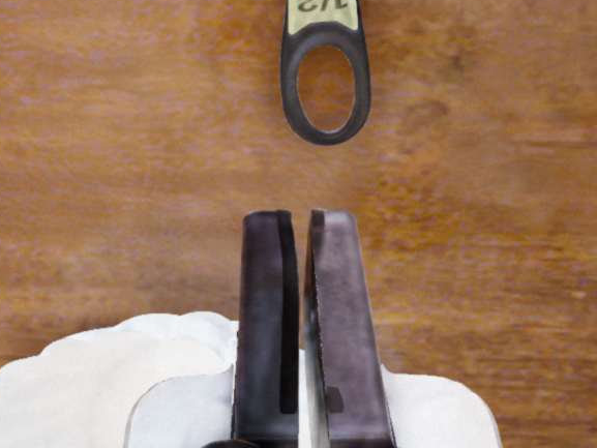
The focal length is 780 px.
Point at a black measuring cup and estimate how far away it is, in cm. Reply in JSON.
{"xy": [319, 23], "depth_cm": 19.0}
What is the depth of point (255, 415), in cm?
8.1
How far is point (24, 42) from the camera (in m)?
0.233
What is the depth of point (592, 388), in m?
0.267
